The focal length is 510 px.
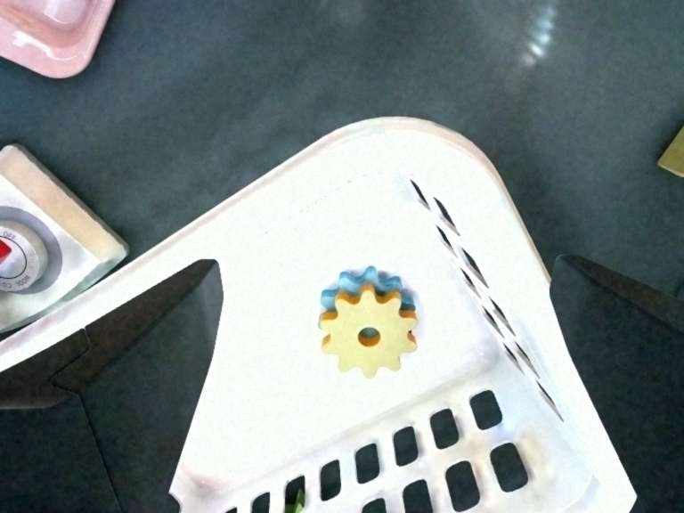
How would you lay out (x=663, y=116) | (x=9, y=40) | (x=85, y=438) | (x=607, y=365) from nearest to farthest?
(x=85, y=438) → (x=607, y=365) → (x=9, y=40) → (x=663, y=116)

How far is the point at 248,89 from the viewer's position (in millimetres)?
252

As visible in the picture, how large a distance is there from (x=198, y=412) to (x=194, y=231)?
0.193 meters

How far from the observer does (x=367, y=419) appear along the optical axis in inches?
12.54

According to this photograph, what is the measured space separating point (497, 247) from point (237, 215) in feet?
0.269

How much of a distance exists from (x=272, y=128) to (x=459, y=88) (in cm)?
9.5

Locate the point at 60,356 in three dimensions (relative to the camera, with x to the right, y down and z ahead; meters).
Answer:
(-0.039, 0.014, 0.070)

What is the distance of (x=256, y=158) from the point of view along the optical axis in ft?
0.869

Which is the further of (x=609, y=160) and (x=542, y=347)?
(x=609, y=160)

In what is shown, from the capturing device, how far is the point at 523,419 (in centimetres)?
26.1

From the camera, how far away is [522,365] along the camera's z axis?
245 millimetres

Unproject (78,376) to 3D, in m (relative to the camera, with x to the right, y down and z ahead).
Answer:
(-0.034, 0.015, 0.065)

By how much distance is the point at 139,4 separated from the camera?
0.238 m

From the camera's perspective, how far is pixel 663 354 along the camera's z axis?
7.7cm

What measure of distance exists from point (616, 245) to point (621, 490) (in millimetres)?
135

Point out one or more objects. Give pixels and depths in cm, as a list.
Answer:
- blue wavy toy (328,297): 27.7 cm
- yellow toothed disc (381,311): 26.9 cm

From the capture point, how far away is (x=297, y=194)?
155 millimetres

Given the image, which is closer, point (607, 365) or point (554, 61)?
point (607, 365)
